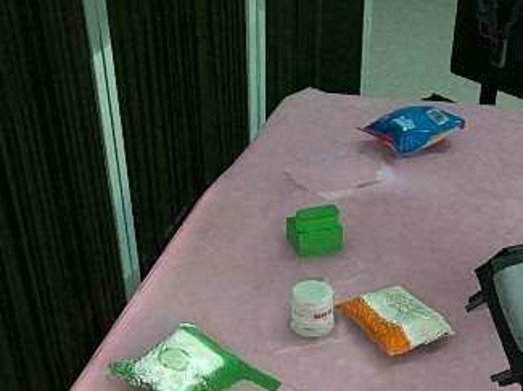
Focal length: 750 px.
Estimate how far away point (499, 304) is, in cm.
58.7
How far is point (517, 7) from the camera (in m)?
1.01
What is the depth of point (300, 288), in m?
0.91
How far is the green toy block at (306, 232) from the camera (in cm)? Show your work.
True size ≈ 8.3 cm
Edges: (286, 236), (342, 225)
Size in the image = √((342 − 286)² + (236 − 225)²) = 57 px
Distance from the camera = focal length × true size ÷ size in the image = 750 × 8.3 ÷ 57 = 109.2 cm
